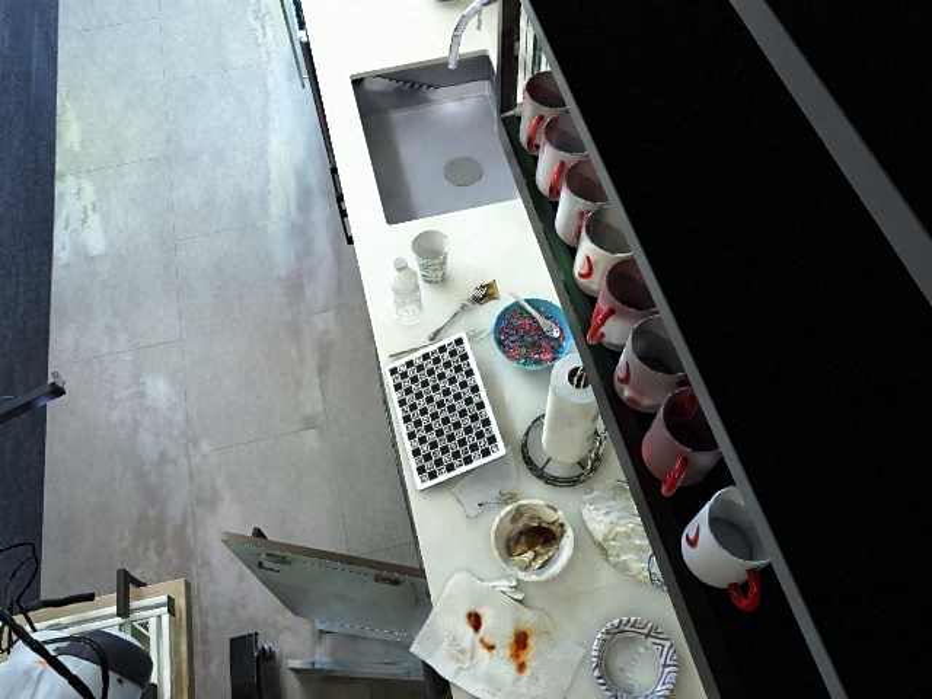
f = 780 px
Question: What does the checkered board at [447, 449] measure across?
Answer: 0.20 metres

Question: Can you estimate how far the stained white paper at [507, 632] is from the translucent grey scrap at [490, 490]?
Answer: 0.28 metres

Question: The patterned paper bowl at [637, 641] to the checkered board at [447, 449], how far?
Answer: 0.51 metres

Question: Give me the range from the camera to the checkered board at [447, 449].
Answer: 1.59 metres

